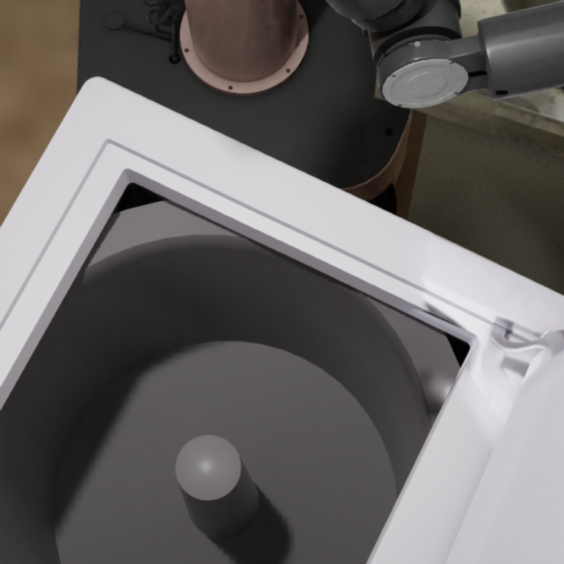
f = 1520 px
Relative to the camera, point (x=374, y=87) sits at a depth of 2.24 m.
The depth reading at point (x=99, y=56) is 2.26 m.
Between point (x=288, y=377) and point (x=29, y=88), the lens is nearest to point (x=288, y=377).
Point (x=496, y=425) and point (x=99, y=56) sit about 1.02 m from each other.
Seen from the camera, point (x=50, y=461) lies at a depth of 1.89 m.
